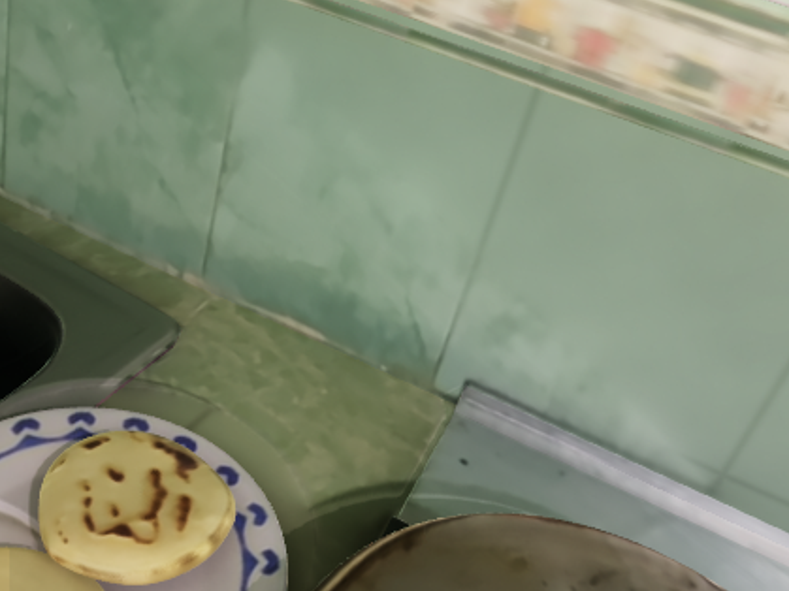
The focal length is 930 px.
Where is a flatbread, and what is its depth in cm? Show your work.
Location: (113, 477)
Edges: (40, 508), (235, 508)
Span in the image = 235 − 40 = 195 px
Actual span ≈ 10.7 cm
Distance = focal length × actual span ÷ span in the image = 930 × 10.7 ÷ 195 = 51.0 cm
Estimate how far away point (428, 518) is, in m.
0.57
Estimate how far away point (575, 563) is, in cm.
51.4
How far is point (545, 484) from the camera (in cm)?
62.1
